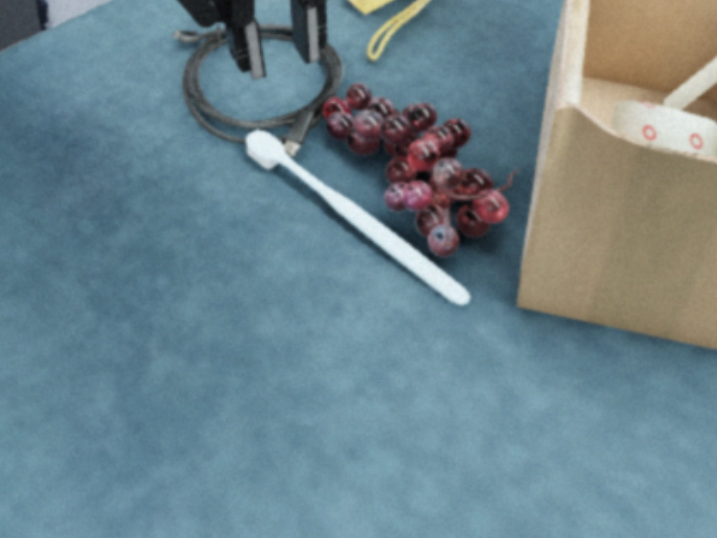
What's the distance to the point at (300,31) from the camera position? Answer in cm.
Its depth is about 68cm.
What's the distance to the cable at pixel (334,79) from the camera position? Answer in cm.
Its depth is about 90cm.
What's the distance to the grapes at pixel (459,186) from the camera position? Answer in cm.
Its depth is about 81cm.
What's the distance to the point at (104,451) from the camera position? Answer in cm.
Its depth is about 70cm.
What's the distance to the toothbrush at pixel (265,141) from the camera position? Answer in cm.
Its depth is about 84cm.
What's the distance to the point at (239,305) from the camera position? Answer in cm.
Its depth is about 77cm.
